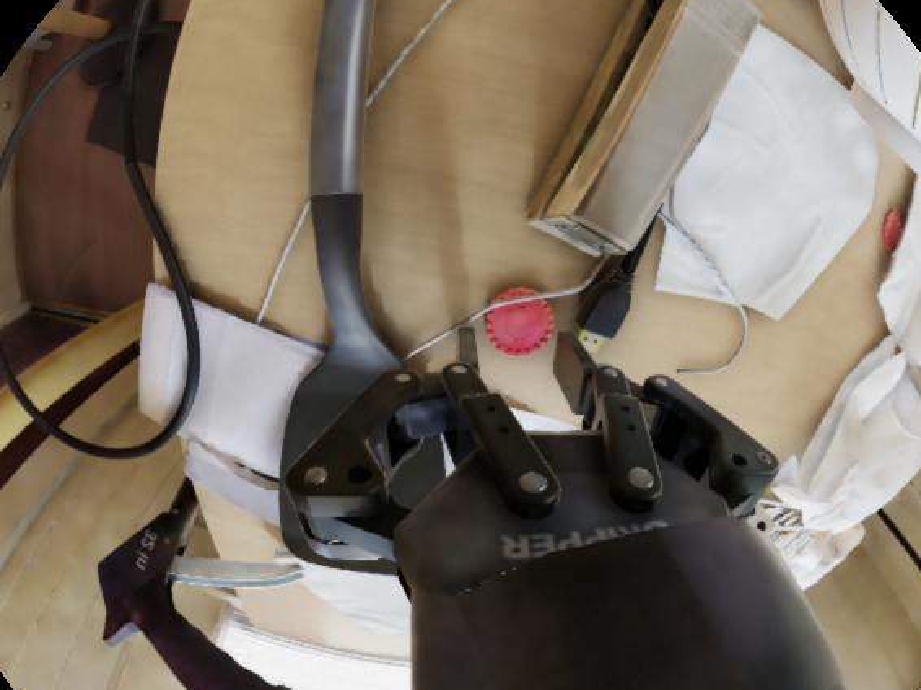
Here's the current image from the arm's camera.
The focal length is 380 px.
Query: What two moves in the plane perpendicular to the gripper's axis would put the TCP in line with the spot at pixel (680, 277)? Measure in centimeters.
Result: The in-plane displacement from the gripper axis to the spot at pixel (680, 277) amounts to 8.5 cm to the right and 3.5 cm up.
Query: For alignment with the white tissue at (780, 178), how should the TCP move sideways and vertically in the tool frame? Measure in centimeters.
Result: You'd go 14.6 cm to the right and 9.8 cm up.
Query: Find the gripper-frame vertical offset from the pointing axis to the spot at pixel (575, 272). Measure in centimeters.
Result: For the arm to point straight at the spot at pixel (575, 272), its up/down shift in the tool frame is 3.3 cm up.
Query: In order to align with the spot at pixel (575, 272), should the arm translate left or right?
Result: From what I can see, right.
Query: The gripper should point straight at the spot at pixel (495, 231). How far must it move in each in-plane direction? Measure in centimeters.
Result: 0.9 cm to the left and 5.1 cm up should do it.
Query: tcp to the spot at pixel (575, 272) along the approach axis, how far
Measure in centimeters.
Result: I'd say 0.8 cm.
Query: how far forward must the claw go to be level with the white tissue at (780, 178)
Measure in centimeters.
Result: 0.7 cm more.
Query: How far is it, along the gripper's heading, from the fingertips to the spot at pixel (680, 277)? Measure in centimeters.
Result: 0.6 cm or so.
